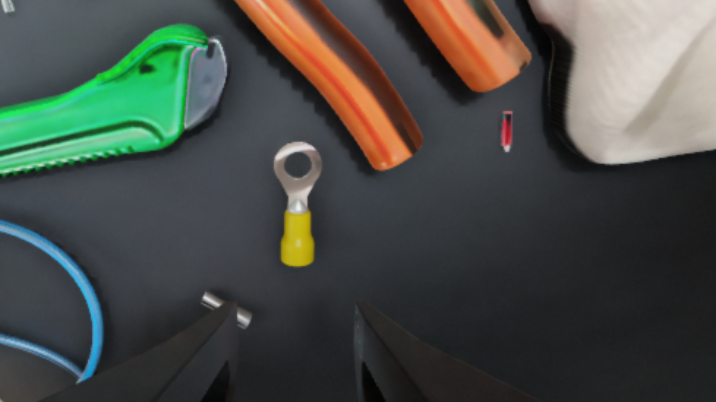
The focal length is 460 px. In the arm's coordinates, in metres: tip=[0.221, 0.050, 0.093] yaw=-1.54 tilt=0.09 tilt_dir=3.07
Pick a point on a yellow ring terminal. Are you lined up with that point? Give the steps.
Yellow ring terminal: at (299, 249)
Spot straight below the gripper: (298, 226)
Gap right in the picture ≈ 0.000 m
Gap up in the picture ≈ -0.007 m
Picture right, in the arm's axes = (cos(yaw), sin(yaw)) = (cos(-1.54), sin(-1.54)) = (0.031, -1.000)
Picture up, in the arm's axes = (-sin(yaw), cos(yaw)) = (1.000, 0.031)
Move = gap right × picture right + gap up × picture up = 0.000 × (0.031, -1.000) + (-0.007) × (1.000, 0.031) = (-0.007, 0.000) m
Goal = tip + move = (0.221, 0.050) + (-0.007, 0.000) = (0.214, 0.050) m
Distance to move = √((-0.007)² + 0.000²) = 0.007 m
Lined up (within 0.02 m)? 0.007 < 0.02, so yes
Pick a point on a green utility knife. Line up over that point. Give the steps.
Green utility knife: at (119, 113)
Spot straight below the gripper: (298, 226)
Gap right in the picture ≈ -0.057 m
Gap up in the picture ≈ 0.043 m
Picture right, in the arm's axes = (cos(yaw), sin(yaw)) = (cos(-1.54), sin(-1.54)) = (0.031, -1.000)
Picture up, in the arm's axes = (-sin(yaw), cos(yaw)) = (1.000, 0.031)
Move = gap right × picture right + gap up × picture up = -0.057 × (0.031, -1.000) + 0.043 × (1.000, 0.031) = (0.041, 0.058) m
Goal = tip + move = (0.221, 0.050) + (0.041, 0.058) = (0.262, 0.108) m
Distance to move = √(0.041² + 0.058²) = 0.071 m
Lined up already (within 0.02 m)? 0.071 ≥ 0.02, so no
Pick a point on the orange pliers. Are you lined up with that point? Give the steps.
Orange pliers: at (363, 92)
Spot straight below the gripper: (298, 226)
Gap right in the picture ≈ 0.020 m
Gap up in the picture ≈ 0.051 m
Picture right, in the arm's axes = (cos(yaw), sin(yaw)) = (cos(-1.54), sin(-1.54)) = (0.031, -1.000)
Picture up, in the arm's axes = (-sin(yaw), cos(yaw)) = (1.000, 0.031)
Move = gap right × picture right + gap up × picture up = 0.020 × (0.031, -1.000) + 0.051 × (1.000, 0.031) = (0.052, -0.018) m
Goal = tip + move = (0.221, 0.050) + (0.052, -0.018) = (0.273, 0.032) m
Distance to move = √(0.052² + (-0.018)²) = 0.055 m
Lined up (within 0.02 m)? 0.055 ≥ 0.02, so no
